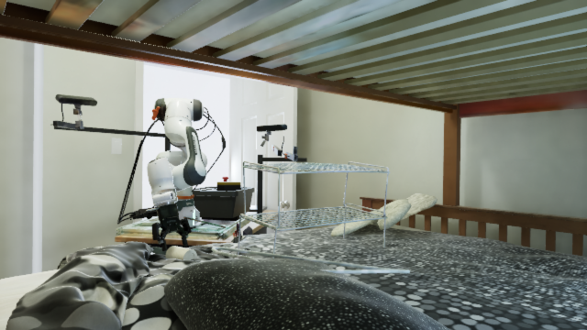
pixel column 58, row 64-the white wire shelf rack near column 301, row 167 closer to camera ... the white wire shelf rack near column 301, row 167
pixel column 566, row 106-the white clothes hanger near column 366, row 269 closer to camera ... the white clothes hanger near column 366, row 269
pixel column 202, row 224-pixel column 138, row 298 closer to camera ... pixel column 138, row 298
